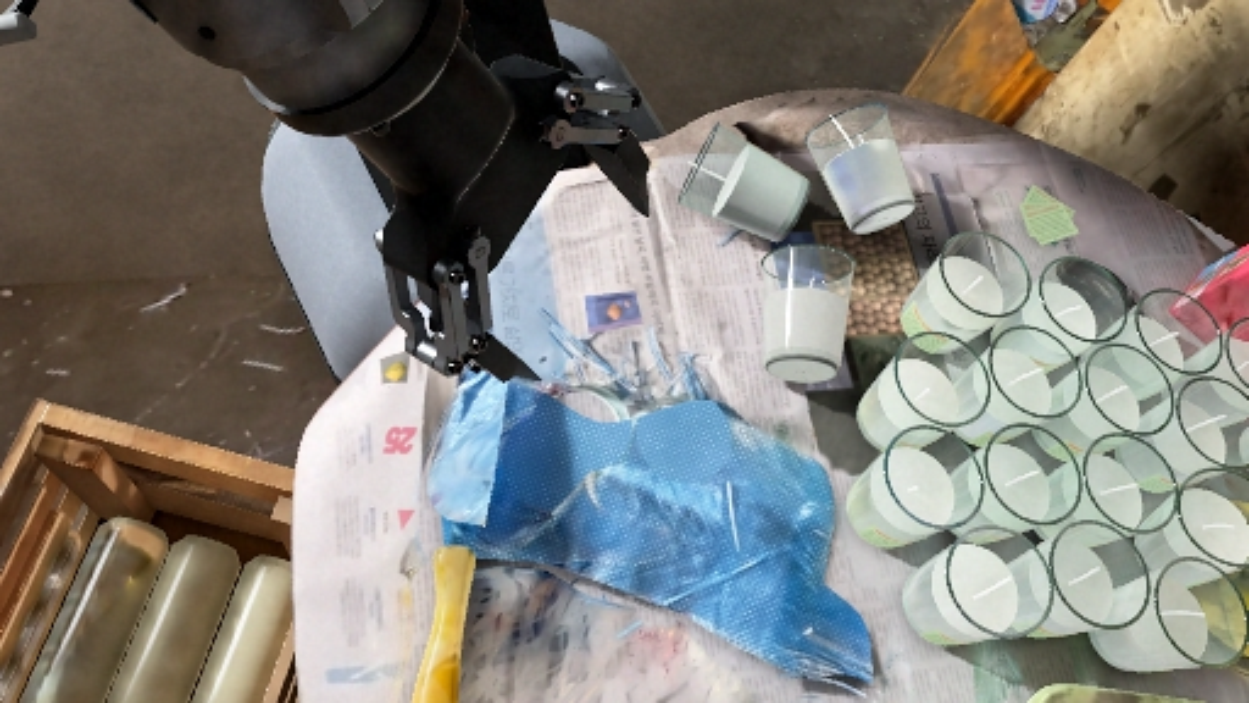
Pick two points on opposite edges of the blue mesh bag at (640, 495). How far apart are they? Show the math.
True size ≈ 28.0 cm
Edge pixels: (444, 419), (826, 567)
Size in pixels = √((826 − 444)² + (567 − 419)²) = 410 px
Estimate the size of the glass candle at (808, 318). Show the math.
True size ≈ 10.1 cm
Edge pixels: (808, 244), (808, 383)
Size in pixels = 383 − 244 = 139 px
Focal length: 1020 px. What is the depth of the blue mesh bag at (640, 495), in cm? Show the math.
Distance = focal length × true size / size in pixels = 1020 × 28.0 / 410 = 69.7 cm
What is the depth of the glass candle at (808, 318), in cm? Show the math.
Distance = focal length × true size / size in pixels = 1020 × 10.1 / 139 = 74.1 cm
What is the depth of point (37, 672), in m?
1.114
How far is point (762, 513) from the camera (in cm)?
70.9
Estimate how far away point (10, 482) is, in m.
1.017
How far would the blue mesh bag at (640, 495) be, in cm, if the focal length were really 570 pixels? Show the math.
Distance = focal length × true size / size in pixels = 570 × 28.0 / 410 = 38.9 cm
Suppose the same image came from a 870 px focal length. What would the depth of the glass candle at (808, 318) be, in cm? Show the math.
Distance = focal length × true size / size in pixels = 870 × 10.1 / 139 = 63.2 cm
